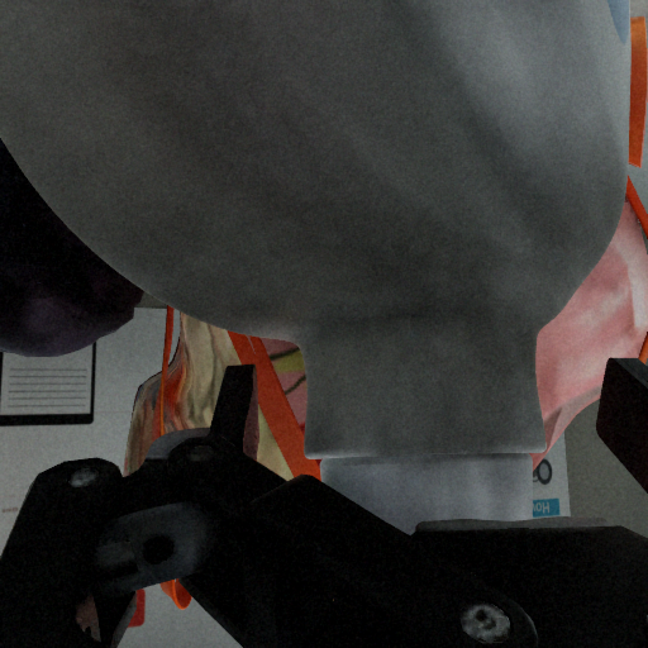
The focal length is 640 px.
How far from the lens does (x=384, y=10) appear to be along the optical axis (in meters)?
0.108

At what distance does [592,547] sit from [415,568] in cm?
3.1

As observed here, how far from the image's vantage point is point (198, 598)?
112mm

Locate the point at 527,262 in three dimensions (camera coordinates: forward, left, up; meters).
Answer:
(0.129, -0.041, 0.012)

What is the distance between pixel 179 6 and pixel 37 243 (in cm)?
28.9

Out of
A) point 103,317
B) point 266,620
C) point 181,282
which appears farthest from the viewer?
point 103,317

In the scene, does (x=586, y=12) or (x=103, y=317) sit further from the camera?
(x=103, y=317)

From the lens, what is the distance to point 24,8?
3.47 inches

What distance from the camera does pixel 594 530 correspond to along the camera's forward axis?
0.097 metres

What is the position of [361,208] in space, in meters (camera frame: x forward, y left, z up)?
(0.096, -0.006, 0.017)

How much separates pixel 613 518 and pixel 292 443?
3.155 ft

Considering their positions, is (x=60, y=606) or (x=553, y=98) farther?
(x=553, y=98)

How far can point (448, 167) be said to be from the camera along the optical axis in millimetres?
112

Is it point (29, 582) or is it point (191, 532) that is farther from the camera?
point (191, 532)

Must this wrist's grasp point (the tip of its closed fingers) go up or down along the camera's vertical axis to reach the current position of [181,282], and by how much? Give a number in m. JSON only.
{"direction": "up", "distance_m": 0.021}

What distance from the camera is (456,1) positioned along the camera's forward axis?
0.111 meters

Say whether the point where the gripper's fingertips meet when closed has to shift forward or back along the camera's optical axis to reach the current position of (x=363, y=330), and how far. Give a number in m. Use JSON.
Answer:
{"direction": "back", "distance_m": 0.045}

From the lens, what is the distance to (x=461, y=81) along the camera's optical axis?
0.118 metres

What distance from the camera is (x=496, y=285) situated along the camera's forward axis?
12.4 centimetres

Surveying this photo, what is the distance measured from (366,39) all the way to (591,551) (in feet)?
0.278

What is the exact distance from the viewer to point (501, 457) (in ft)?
0.421

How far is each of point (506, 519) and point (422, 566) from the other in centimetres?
5.6

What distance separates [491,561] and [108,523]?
5.9 centimetres

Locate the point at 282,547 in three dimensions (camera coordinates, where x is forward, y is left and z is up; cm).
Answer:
(8.7, 0.6, -3.0)

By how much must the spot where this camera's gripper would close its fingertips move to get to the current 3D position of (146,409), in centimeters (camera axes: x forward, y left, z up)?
(34.4, 16.8, -5.6)

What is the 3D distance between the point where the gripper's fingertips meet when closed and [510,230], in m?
0.057

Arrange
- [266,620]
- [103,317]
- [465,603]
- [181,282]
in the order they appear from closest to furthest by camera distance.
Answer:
[465,603] → [266,620] → [181,282] → [103,317]
